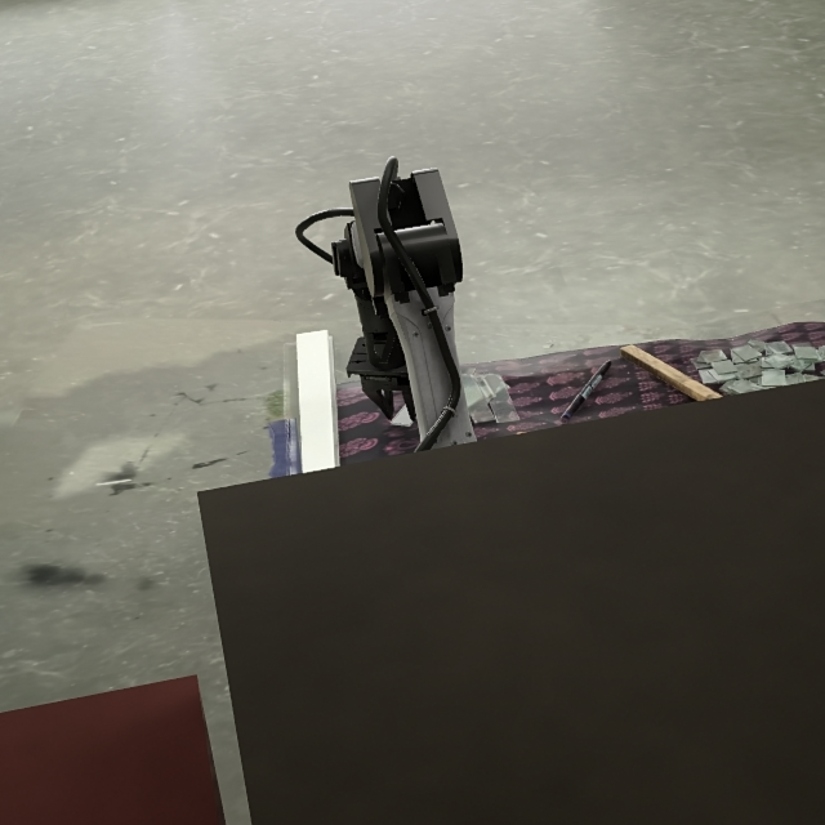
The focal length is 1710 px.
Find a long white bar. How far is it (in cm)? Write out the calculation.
Pixel: (311, 405)
Opposite edges: (299, 402), (336, 400)
Apparent size = √((336 - 299)² + (402 - 400)²) = 37 px
Actual size ≈ 4.8 cm
Depth = focal length × actual size / apparent size = 1710 × 4.8 / 37 = 221.8 cm
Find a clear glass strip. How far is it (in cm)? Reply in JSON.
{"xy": [504, 407], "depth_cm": 212.2}
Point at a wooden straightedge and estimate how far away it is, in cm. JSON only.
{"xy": [634, 353], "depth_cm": 218.1}
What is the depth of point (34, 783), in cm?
100.1
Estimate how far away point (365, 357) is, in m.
2.058
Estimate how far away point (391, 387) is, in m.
2.045
